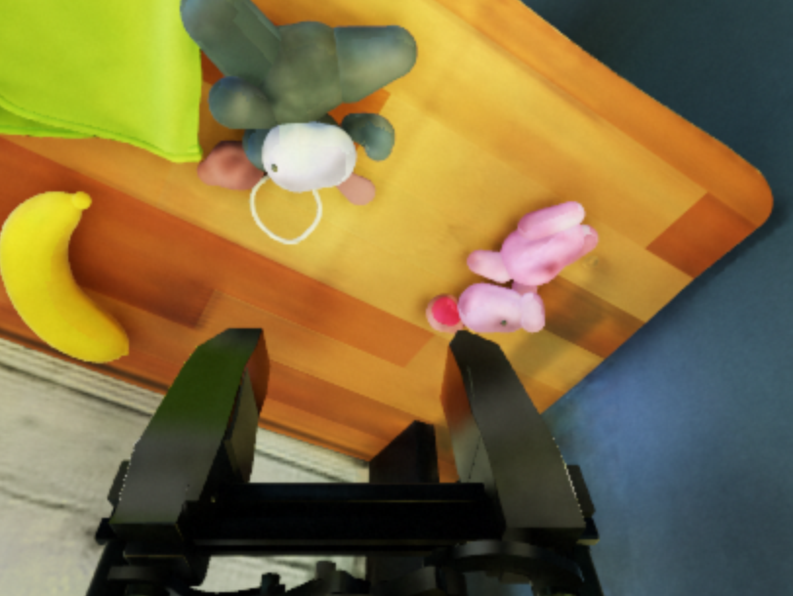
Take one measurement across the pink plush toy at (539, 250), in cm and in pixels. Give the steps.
Actual span ≈ 6.8 cm
Edge pixels: (473, 330), (579, 203)
Span in the image = √((579 - 473)² + (330 - 203)²) = 165 px
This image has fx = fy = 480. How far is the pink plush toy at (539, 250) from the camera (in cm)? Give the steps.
Distance from the camera = focal length × actual span / span in the image = 480 × 6.8 / 165 = 19.8 cm
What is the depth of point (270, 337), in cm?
24.2
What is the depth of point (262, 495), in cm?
10.0
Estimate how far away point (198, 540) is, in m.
0.094
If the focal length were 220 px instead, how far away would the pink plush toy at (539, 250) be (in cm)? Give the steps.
Distance from the camera = focal length × actual span / span in the image = 220 × 6.8 / 165 = 9.1 cm
